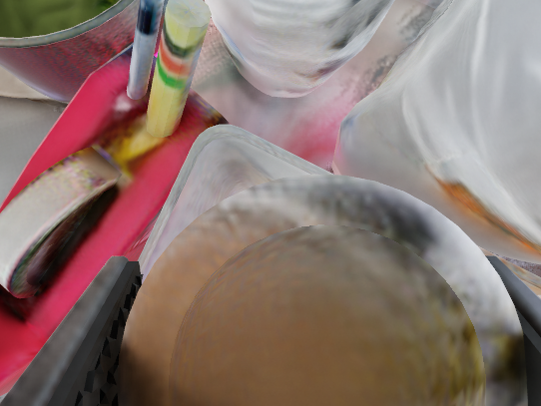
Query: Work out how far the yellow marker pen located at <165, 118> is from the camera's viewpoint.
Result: 20.6 centimetres
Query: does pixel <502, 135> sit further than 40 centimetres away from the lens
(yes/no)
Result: no
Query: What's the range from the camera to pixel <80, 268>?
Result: 23.5 centimetres
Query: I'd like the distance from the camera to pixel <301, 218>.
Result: 7.4 centimetres
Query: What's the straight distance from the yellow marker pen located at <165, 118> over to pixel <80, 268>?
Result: 9.0 centimetres
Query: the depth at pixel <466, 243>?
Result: 7.6 centimetres
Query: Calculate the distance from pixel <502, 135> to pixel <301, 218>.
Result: 12.8 centimetres
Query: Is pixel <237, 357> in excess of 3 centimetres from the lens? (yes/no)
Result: yes
